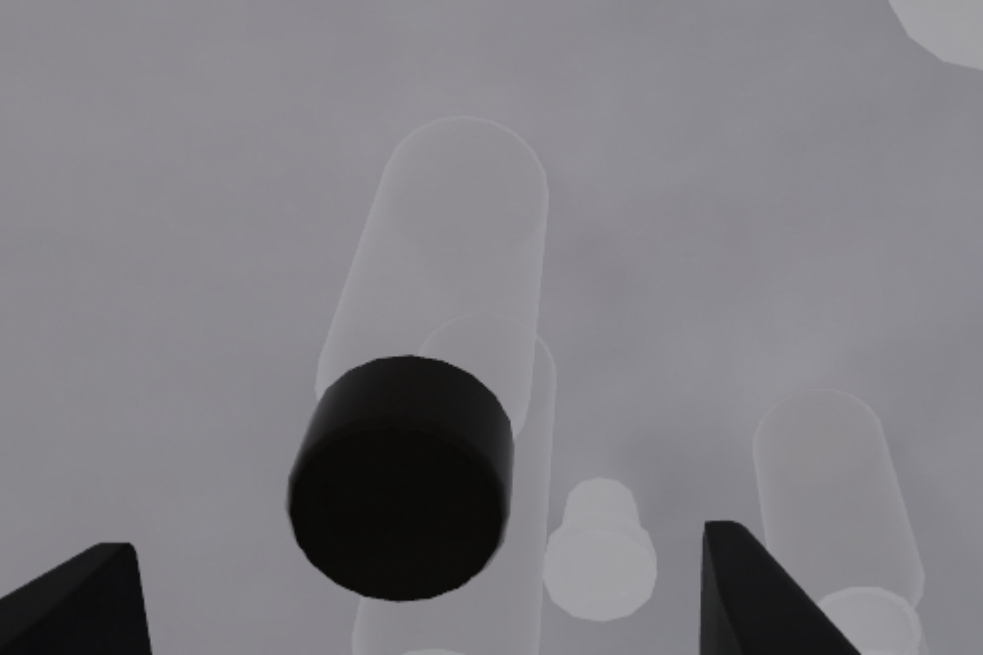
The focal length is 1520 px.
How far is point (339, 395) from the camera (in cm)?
13.4
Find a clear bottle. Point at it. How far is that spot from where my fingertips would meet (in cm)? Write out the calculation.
Where the fingertips would meet: pixel (421, 601), depth ~ 12.3 cm
Clear bottle: pixel (831, 497), depth ~ 18.2 cm
Forward = object depth - fingertip depth = 18.2 - 12.3 = 5.9 cm
Right of the fingertips ~ 4.2 cm
Down from the fingertips ~ 0.5 cm
Total distance = sqrt(forward**2 + right**2 + down**2) = sqrt(5.9**2 + 4.2**2 + 0.5**2) = 7.3 cm
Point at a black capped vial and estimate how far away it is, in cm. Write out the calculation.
Location: (447, 251)
Edge pixels: (326, 341), (532, 376)
Size in pixels = sqrt((532 - 326)**2 + (376 - 341)**2) = 209 px
Real size ~ 2.0 cm
Depth = focal length * real size / size in pixels = 1520 * 2.0 / 209 = 14.5 cm
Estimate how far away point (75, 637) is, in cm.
10.8
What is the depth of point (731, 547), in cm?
11.0
